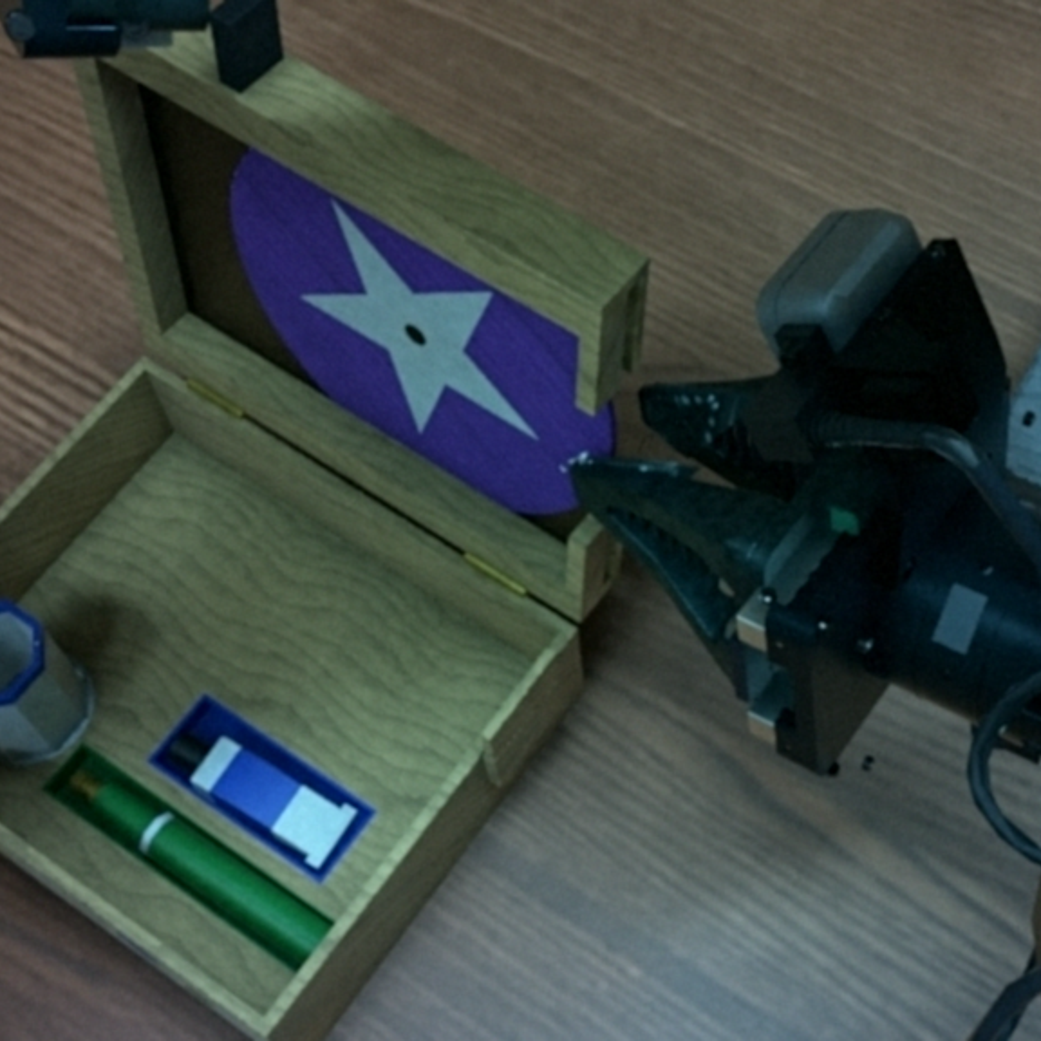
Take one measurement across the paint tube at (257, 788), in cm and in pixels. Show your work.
Actual size ≈ 6.4 cm
Endpoints: (177, 737), (337, 840)
Apparent size = √((337 - 177)² + (840 - 737)²) = 190 px
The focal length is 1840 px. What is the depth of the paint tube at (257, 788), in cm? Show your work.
Depth = focal length × actual size / apparent size = 1840 × 6.4 / 190 = 62.0 cm
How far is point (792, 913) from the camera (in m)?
0.590
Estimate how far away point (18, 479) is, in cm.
66.2
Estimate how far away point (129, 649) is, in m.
0.618
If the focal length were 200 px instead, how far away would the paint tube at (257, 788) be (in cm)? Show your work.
Depth = focal length × actual size / apparent size = 200 × 6.4 / 190 = 6.7 cm
